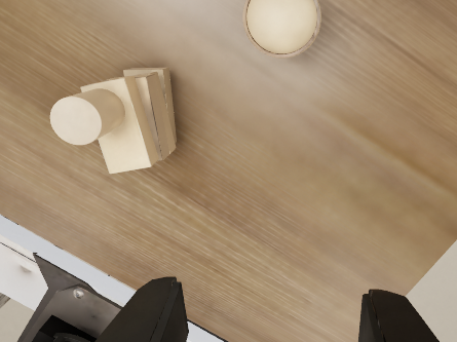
1. Measure how far the light wooden egg at [292, 10] sits above or below the gripper's centerline in the wrist view.
(A) 8.0 centimetres down (B) 8.0 centimetres up
(B)
2. State the lateral offset of the light wooden egg at [292, 10] with respect to the gripper tips.
0.8 centimetres right
3. Relative to the hand, does the surface at [21, 123] fall on the left or right?
(A) right (B) left
(B)
4. Is 20 centimetres more than the distance from the fingertips to the light wooden cylinder at [89, 125]?
(A) Yes (B) No
(A)
